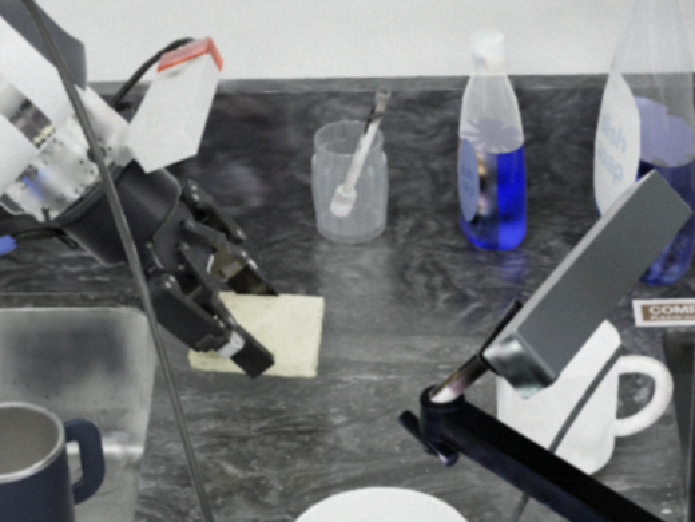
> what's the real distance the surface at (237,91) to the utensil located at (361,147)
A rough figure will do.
0.1 metres
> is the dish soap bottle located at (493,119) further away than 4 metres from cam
no
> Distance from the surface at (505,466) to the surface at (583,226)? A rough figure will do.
0.6 metres
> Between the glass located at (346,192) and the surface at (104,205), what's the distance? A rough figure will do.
0.3 metres
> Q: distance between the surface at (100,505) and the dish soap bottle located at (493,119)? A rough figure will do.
0.4 metres
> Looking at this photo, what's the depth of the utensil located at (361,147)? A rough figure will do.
1.9 metres
